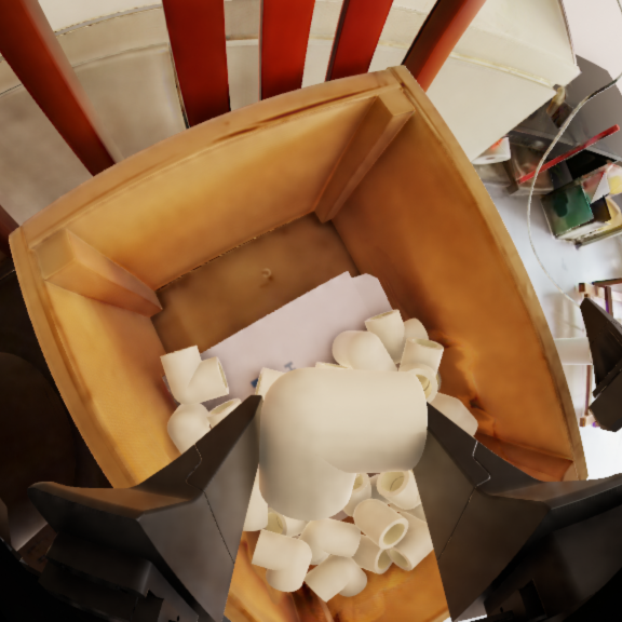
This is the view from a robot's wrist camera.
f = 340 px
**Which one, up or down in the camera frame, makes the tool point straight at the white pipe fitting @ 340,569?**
down

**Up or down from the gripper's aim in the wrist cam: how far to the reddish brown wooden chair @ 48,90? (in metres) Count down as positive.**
-0.150

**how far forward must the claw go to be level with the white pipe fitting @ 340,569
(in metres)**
0.041

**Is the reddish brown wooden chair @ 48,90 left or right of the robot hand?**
left

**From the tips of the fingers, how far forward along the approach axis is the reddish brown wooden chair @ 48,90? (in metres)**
0.073

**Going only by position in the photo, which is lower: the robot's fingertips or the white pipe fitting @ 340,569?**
the white pipe fitting @ 340,569

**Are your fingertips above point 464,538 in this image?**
yes

